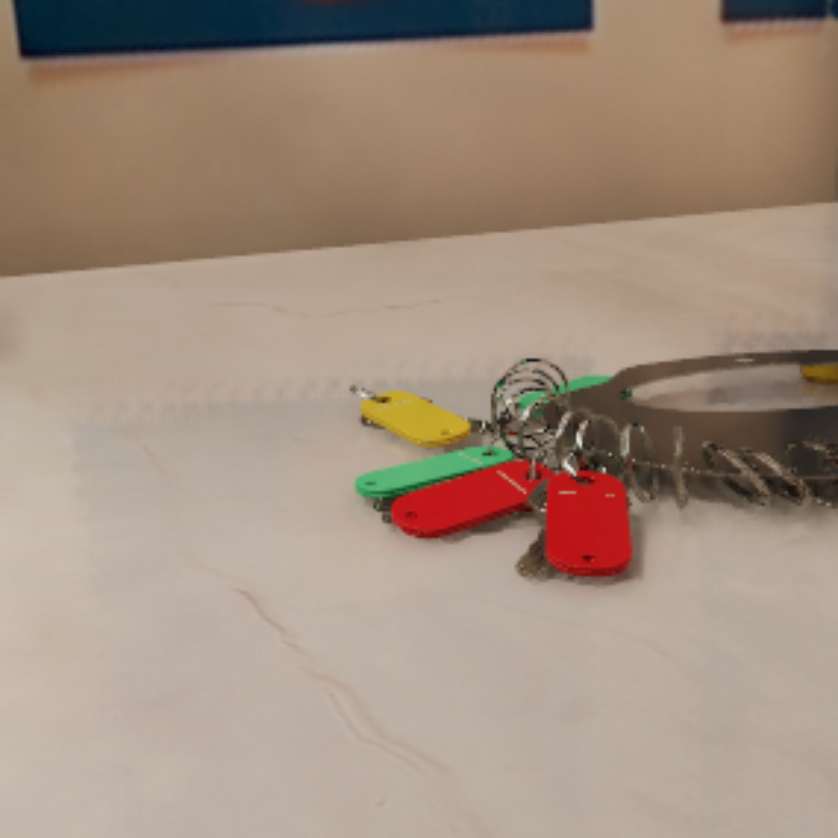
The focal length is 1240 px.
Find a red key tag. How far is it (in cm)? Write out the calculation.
Pixel: (571, 545)
Edge pixels: (535, 513), (628, 513)
Span in pixels = 628 - 535 = 93 px
True span ≈ 2.5 cm
Depth = focal length · true span / span in pixels = 1240 · 2.5 / 93 = 33.3 cm
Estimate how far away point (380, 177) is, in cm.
92.1
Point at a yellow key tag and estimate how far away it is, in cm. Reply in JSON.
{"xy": [439, 421], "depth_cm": 42.1}
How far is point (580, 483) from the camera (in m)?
0.345
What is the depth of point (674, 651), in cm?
27.2
